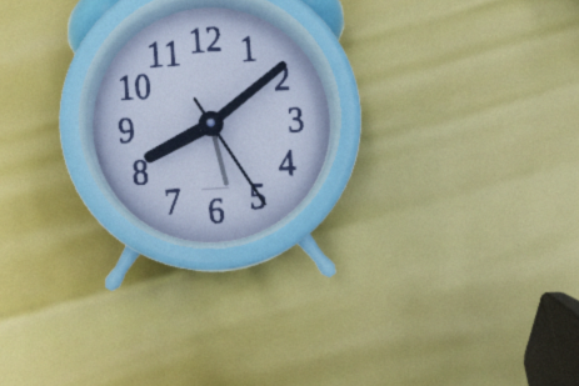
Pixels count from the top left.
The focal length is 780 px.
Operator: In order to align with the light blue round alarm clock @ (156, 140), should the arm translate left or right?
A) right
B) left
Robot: B)
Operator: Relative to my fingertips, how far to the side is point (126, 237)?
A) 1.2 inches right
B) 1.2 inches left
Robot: B)
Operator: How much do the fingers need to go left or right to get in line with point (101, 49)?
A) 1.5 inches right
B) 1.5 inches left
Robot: B)
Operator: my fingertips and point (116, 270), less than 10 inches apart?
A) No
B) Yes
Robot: B)
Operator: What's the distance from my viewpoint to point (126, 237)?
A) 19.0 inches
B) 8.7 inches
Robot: B)
